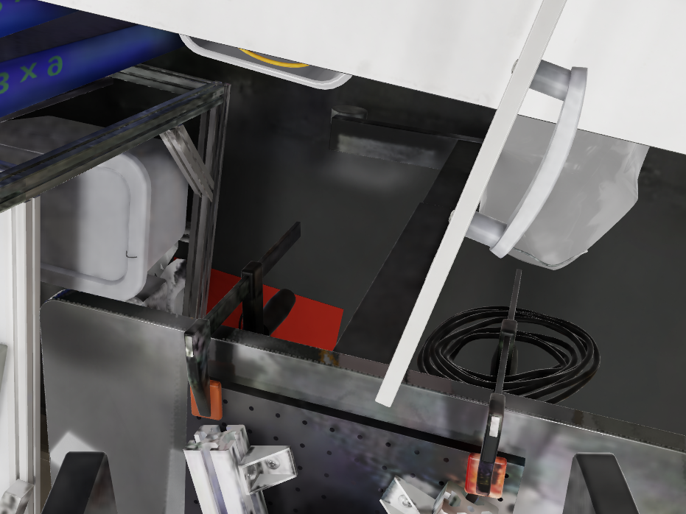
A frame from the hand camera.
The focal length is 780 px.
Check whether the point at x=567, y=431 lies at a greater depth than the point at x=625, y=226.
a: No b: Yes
a
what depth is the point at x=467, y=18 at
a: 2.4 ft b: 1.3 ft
a
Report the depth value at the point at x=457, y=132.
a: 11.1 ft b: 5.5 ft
b
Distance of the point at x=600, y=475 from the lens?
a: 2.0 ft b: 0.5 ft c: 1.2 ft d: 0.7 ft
b
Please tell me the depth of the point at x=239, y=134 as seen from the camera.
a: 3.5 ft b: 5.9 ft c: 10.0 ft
b
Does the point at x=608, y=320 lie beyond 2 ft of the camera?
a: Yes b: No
a
